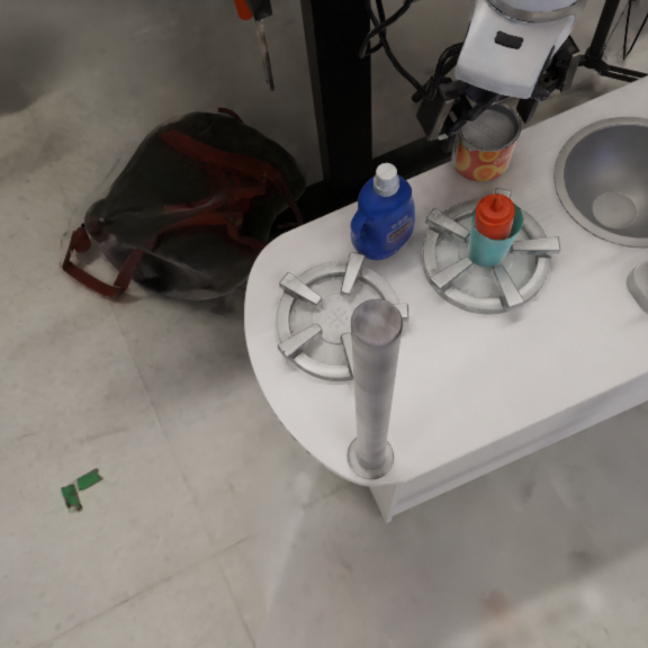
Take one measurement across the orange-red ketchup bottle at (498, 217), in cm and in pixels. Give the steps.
Physical span ≈ 3.4 cm
Opposite edges: (475, 212), (512, 220)
Span in the image = √((512 - 475)² + (220 - 212)²) = 38 px
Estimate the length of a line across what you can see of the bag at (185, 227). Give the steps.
Physical span ≈ 35.6 cm
Opposite edges: (141, 284), (261, 132)
Span in the image = √((261 - 141)² + (284 - 132)²) = 194 px
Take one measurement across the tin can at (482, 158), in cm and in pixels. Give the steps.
Physical span ≈ 6.1 cm
Opposite edges: (452, 154), (508, 163)
Span in the image = √((508 - 452)² + (163 - 154)²) = 57 px
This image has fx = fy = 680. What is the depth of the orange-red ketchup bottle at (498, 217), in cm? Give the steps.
Distance = focal length · physical span / span in the image = 680 · 3.4 / 38 = 60.8 cm
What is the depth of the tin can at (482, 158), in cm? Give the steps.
Distance = focal length · physical span / span in the image = 680 · 6.1 / 57 = 72.8 cm
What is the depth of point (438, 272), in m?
0.69
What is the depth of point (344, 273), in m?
0.71
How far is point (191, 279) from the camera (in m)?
1.14
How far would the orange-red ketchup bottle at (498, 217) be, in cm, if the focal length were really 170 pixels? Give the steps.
Distance = focal length · physical span / span in the image = 170 · 3.4 / 38 = 15.2 cm
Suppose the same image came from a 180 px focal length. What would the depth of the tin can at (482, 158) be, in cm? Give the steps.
Distance = focal length · physical span / span in the image = 180 · 6.1 / 57 = 19.3 cm
